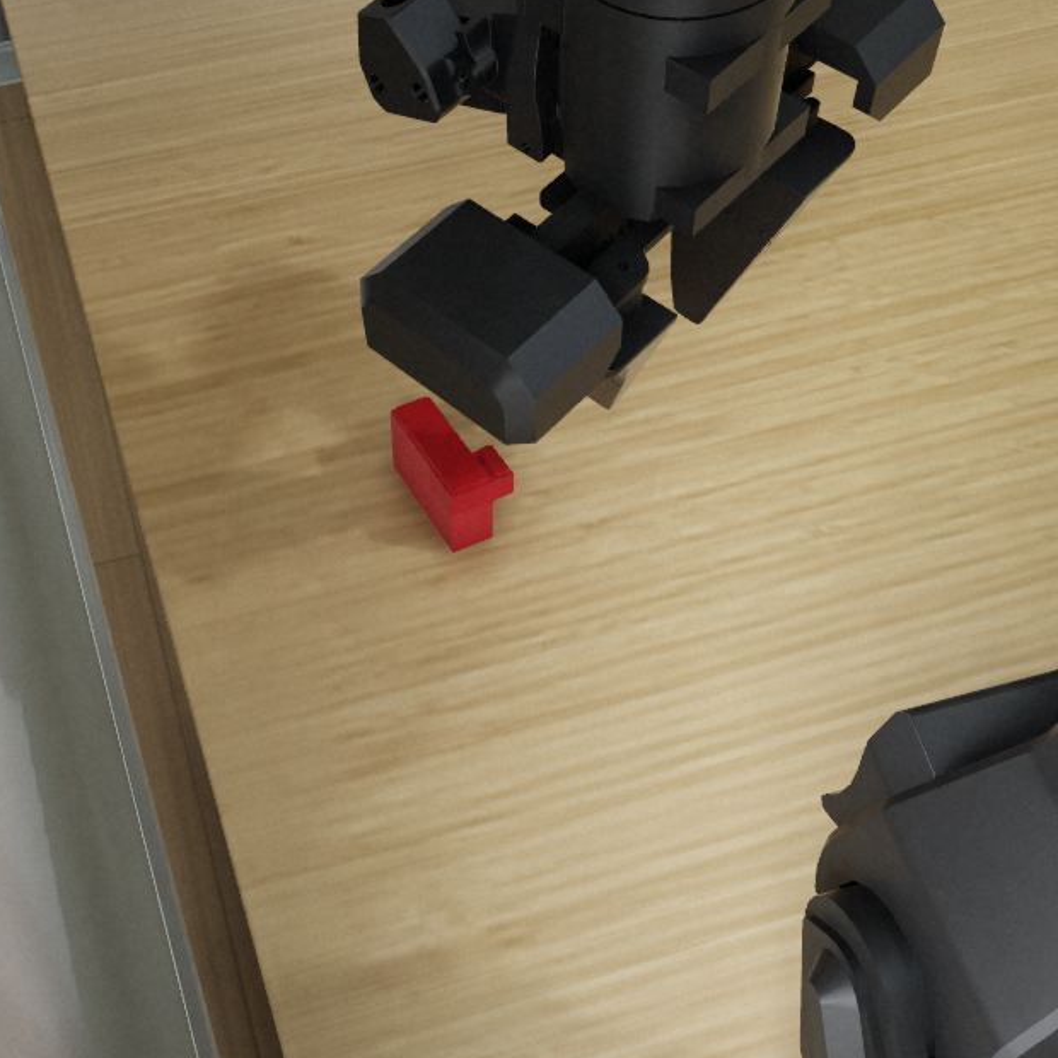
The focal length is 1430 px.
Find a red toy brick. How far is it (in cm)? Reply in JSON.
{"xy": [444, 483], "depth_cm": 48.7}
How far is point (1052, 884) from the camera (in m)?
0.225
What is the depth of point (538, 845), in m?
0.430
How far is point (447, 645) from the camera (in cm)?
47.9
